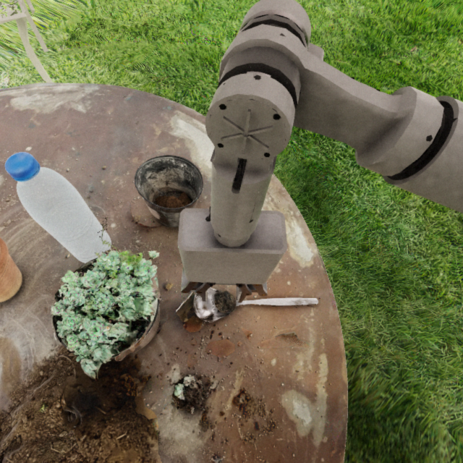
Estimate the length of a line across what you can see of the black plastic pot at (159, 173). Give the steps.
Actual span ≈ 11.2 cm
Edges: (146, 203), (199, 171)
Span in pixels = √((199 - 146)² + (203 - 171)²) = 62 px
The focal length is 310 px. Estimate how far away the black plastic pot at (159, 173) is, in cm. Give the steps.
Depth = focal length × actual span / span in pixels = 310 × 11.2 / 62 = 56.0 cm
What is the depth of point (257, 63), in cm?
15.4
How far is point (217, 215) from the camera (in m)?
0.230
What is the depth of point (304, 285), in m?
0.548
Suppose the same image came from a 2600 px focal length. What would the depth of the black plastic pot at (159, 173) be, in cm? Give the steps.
Depth = focal length × actual span / span in pixels = 2600 × 11.2 / 62 = 469.7 cm
